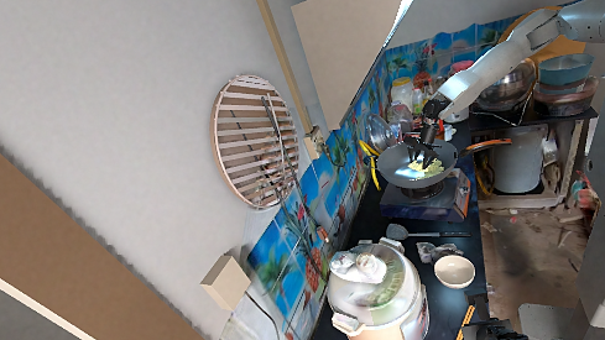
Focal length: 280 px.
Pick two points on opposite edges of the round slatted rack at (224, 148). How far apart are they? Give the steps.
Physical size ≈ 32.6 cm
Opposite edges: (240, 75), (267, 207)
Size in pixels = √((267 − 240)² + (207 − 75)²) = 135 px
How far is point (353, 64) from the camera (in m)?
0.951
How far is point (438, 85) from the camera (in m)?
1.974
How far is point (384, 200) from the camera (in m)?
1.302
